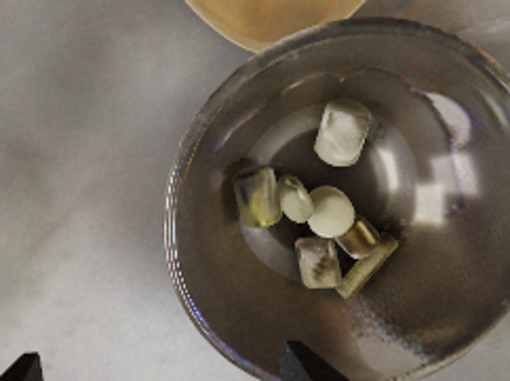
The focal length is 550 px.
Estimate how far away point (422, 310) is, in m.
0.240
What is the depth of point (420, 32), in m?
0.190
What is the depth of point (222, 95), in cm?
19.4
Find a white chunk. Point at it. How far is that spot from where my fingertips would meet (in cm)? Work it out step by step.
Where the fingertips would meet: at (163, 371), depth ≈ 10.9 cm
White chunk: at (342, 150), depth ≈ 23.1 cm
Ahead = object depth - fingertip depth = 23.1 - 10.9 = 12.2 cm
Right of the fingertips ≈ 7.2 cm
Down from the fingertips ≈ -5.1 cm
Total distance = √(ahead² + right² + down²) = √(12.2² + 7.2² + (-5.1)²) = 15.1 cm
